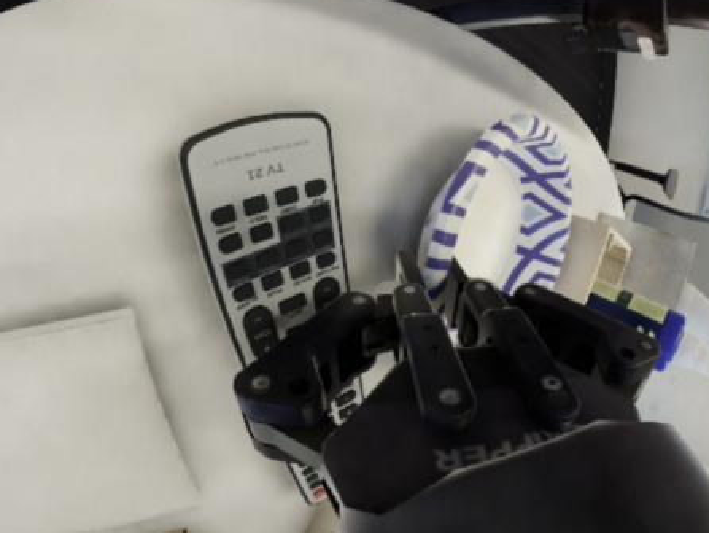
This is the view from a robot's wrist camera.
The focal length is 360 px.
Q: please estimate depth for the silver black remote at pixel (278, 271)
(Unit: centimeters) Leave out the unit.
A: 11.5
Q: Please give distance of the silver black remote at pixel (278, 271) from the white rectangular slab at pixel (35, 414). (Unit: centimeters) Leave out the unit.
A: 11.2
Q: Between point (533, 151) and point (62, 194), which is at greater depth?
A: point (533, 151)
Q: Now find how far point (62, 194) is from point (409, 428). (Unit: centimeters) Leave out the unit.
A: 11.9
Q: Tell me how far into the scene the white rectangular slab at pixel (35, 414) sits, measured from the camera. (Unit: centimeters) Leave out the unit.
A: 8.7
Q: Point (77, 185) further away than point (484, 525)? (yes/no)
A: yes
